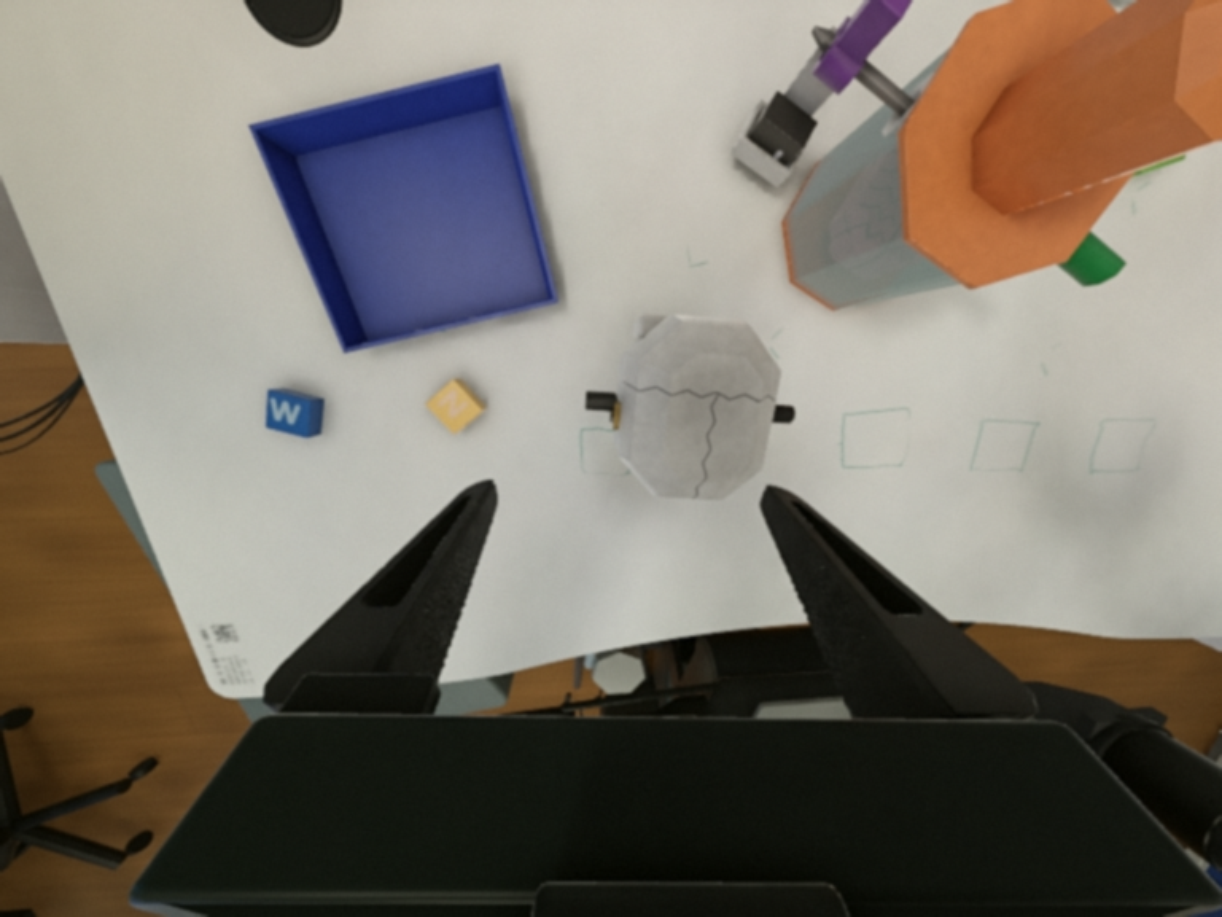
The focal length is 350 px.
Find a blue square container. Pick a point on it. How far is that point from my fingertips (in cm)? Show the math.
Where the fingertips would meet: pixel (631, 499), depth ≈ 12.4 cm
Blue square container: pixel (374, 247), depth ≈ 24.2 cm
Forward = object depth − fingertip depth = 24.2 − 12.4 = 11.8 cm
Right of the fingertips ≈ -16.8 cm
Down from the fingertips ≈ -15.8 cm
Distance = √(forward² + right² + down²) = √(11.8² + (-16.8)² + (-15.8)²) = 25.9 cm
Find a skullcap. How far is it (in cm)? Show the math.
Location: (704, 390)
Edges: (690, 498), (706, 316)
Size in pixels = √((706 − 690)² + (498 − 316)²) = 183 px
Physical size ≈ 9.2 cm
Depth = focal length × physical size ÷ size in pixels = 350 × 9.2 ÷ 183 = 17.6 cm
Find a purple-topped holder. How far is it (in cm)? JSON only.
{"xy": [839, 75], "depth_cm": 15.7}
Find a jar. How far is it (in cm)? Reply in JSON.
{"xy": [855, 241], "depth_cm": 19.5}
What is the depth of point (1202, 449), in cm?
32.1
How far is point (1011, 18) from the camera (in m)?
0.14
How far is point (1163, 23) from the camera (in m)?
0.10
